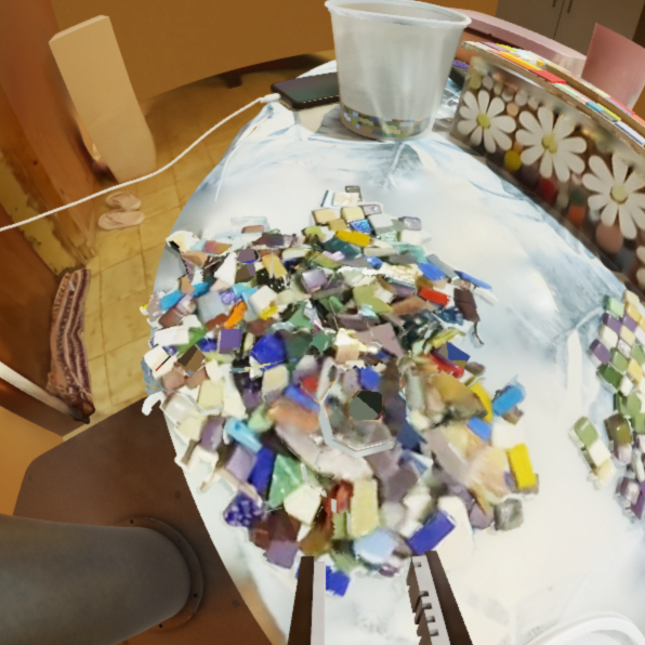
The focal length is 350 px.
Estimate the distance between the camera and the spot at (328, 79). Measure in centimetres. A rough figure will do.
Its depth is about 34 centimeters.
Determine whether the mosaic wooden box at (562, 137) is located at a distance greater than 30 centimeters from the camera.
No.
Tell me the distance between the striped rug at (77, 381) and the spot at (311, 397). Measure in centimetres. A rough figure will do.
Looks like 114 centimeters.
Would you say the striped rug at (77, 381) is behind the translucent plastic tub at (387, 103), depth-wise, from the camera's view?
Yes.
What's the distance to the spot at (526, 58) from the camera position? Measure in centimetres. A rough figure will do.
About 21 centimeters from the camera.
Which object, the spot at (78, 326) or the spot at (102, 437), has more distance to the camera?
I think the spot at (78, 326).
depth from camera for the spot at (317, 475)
Measure in centimetres. A rough figure will do.
The camera is 13 centimeters from the spot at (317, 475).
